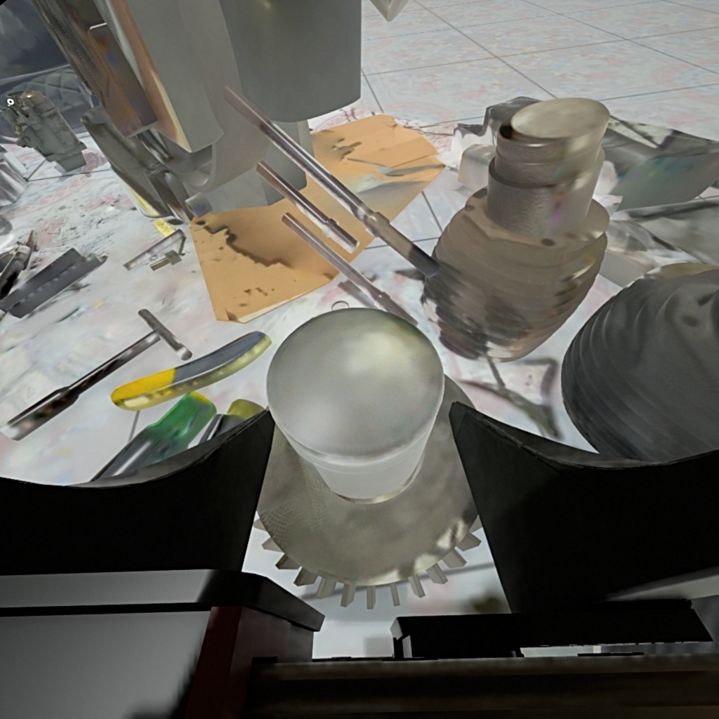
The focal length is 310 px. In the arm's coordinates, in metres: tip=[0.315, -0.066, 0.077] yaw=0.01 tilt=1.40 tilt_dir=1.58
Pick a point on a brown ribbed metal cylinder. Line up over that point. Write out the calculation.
Brown ribbed metal cylinder: pixel (511, 246)
Where the gripper would land: (361, 415)
Gap right in the image ≈ 0.104 m
Gap up in the image ≈ 0.109 m
Image right, in the arm's axes = (cos(yaw), sin(yaw)) = (cos(0.01), sin(0.01)) = (1.000, 0.010)
Image up, in the arm's axes = (-sin(yaw), cos(yaw)) = (-0.010, 1.000)
Move = gap right * image right + gap up * image up = 0.104 * (1.000, 0.010) + 0.109 * (-0.010, 1.000) = (0.103, 0.110) m
Target = tip + move = (0.315, -0.066) + (0.103, 0.110) = (0.418, 0.044) m
Length of the move = sqrt(0.103^2 + 0.110^2) = 0.151 m
Lined up before the move (within 0.02 m)? 0.151 >= 0.02, so no
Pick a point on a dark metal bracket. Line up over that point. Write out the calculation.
Dark metal bracket: pixel (53, 279)
Where the gripper would land: (361, 415)
Gap right in the image ≈ -0.319 m
Gap up in the image ≈ 0.192 m
Image right, in the arm's axes = (cos(yaw), sin(yaw)) = (cos(0.01), sin(0.01)) = (1.000, 0.010)
Image up, in the arm's axes = (-sin(yaw), cos(yaw)) = (-0.010, 1.000)
Move = gap right * image right + gap up * image up = -0.319 * (1.000, 0.010) + 0.192 * (-0.010, 1.000) = (-0.321, 0.189) m
Target = tip + move = (0.315, -0.066) + (-0.321, 0.189) = (-0.006, 0.123) m
Length of the move = sqrt((-0.321)^2 + 0.189^2) = 0.373 m
Lined up before the move (within 0.02 m)? 0.373 >= 0.02, so no
